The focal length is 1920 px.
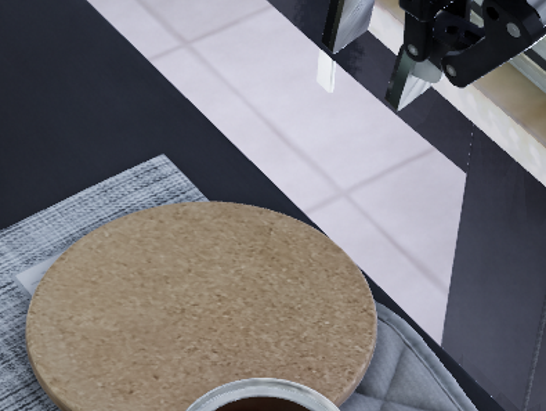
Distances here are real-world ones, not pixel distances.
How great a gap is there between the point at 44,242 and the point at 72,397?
12.8cm

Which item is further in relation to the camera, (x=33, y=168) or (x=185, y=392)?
(x=33, y=168)

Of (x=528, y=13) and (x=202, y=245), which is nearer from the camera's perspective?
(x=528, y=13)

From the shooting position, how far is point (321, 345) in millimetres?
990

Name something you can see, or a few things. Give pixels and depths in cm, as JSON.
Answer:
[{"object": "brown circular board", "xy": [192, 300], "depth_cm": 101.4}]

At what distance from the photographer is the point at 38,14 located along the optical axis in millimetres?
1204

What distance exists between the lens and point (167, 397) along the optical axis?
960mm

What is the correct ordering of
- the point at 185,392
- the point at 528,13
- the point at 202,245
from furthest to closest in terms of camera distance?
the point at 202,245 > the point at 185,392 > the point at 528,13

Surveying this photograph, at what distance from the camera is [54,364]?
38.50 inches

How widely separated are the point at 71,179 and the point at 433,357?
0.243 m

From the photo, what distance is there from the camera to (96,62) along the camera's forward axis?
1174 millimetres

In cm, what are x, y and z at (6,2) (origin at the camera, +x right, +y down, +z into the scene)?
(-16.8, -12.8, 121.1)

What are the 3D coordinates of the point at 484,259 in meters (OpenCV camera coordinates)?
(0.142, 0.036, 1.285)

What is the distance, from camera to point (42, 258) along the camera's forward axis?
3.455 feet

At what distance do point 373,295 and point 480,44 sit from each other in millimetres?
369

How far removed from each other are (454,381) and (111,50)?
1.085 ft

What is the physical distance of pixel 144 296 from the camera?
3.334ft

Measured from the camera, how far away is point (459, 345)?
135.5 cm
